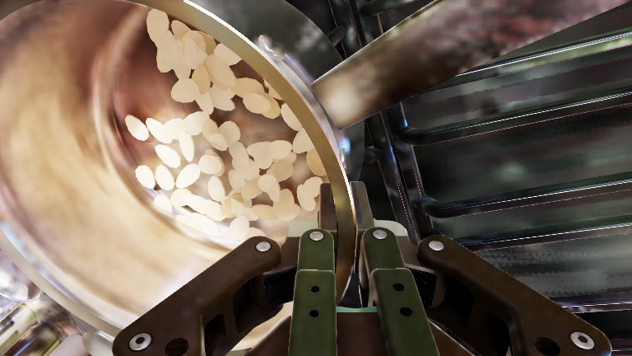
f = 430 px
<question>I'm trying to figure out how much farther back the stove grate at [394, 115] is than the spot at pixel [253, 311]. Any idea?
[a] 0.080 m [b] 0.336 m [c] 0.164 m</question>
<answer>c</answer>
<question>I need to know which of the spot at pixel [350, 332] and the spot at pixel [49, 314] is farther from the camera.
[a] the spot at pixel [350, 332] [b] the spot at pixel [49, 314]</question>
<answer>b</answer>
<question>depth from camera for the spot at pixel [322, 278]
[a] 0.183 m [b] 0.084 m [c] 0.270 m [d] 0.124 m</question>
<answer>d</answer>
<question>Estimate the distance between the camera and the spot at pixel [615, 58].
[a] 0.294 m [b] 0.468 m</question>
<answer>a</answer>
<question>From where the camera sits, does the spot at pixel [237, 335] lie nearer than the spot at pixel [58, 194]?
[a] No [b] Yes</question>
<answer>b</answer>
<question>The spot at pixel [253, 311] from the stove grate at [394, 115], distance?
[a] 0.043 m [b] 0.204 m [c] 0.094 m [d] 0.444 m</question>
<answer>b</answer>
